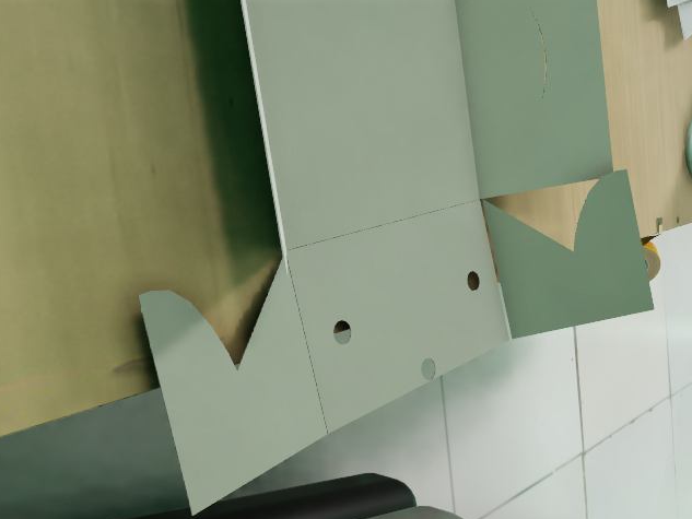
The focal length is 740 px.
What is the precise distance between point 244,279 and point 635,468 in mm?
1089

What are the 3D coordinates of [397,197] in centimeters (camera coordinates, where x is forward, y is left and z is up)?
(30.9, -2.1, 2.6)

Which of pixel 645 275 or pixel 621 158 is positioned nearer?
pixel 645 275

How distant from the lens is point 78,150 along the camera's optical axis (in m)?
0.214

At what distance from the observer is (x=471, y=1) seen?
1.108 feet

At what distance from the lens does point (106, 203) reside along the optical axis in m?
0.220

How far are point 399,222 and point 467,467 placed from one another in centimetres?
61.7

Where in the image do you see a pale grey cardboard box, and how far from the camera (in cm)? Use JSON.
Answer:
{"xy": [459, 78], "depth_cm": 33.9}

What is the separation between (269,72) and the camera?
261 mm

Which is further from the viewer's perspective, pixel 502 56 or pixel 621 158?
pixel 621 158

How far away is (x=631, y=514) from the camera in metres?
1.160

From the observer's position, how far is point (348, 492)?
1.916ft

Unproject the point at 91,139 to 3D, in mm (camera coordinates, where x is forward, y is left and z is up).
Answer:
(217, 75, 35)

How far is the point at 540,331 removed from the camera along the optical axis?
1.160 feet

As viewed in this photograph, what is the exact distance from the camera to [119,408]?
0.552 meters

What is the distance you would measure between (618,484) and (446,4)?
38.98 inches

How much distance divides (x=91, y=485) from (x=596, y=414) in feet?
2.547

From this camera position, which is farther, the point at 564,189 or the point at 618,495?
the point at 618,495
